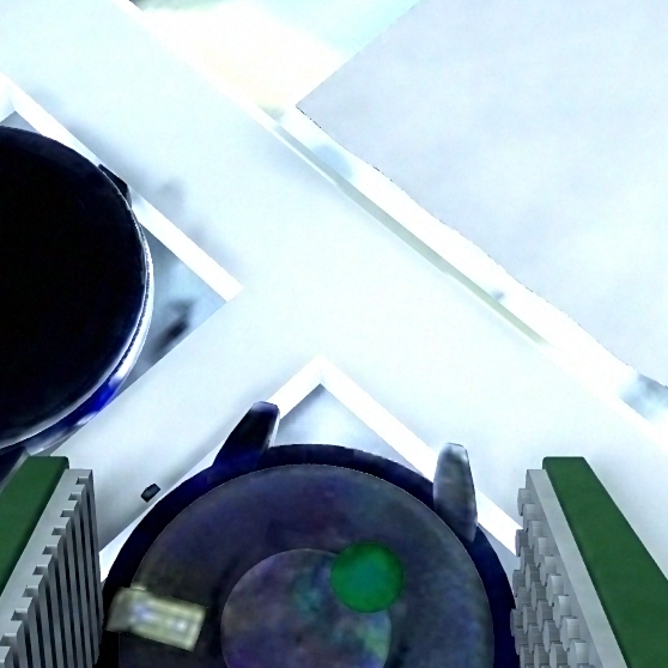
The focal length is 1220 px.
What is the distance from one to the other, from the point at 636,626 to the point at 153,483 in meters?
0.069

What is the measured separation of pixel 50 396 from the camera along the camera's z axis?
0.499 ft

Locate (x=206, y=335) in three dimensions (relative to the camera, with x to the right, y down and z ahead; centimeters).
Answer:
(-1.7, 0.0, 16.1)

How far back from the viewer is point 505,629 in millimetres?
142

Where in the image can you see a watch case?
(257, 657)

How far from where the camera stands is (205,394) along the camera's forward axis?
0.157 metres

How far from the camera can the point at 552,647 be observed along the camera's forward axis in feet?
0.376

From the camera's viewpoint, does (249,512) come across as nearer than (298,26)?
Yes

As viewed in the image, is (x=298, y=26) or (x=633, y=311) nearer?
(x=633, y=311)

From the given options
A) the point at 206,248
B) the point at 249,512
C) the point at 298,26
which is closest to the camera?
the point at 249,512

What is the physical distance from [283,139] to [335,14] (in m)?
0.089

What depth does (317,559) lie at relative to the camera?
141mm

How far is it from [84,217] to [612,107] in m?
0.116

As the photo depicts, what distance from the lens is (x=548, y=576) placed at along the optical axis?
0.384 feet

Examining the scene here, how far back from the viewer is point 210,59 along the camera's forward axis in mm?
250

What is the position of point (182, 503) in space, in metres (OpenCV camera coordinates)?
(-0.019, 0.021, 0.149)

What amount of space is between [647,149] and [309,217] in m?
0.091

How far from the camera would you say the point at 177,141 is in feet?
0.575
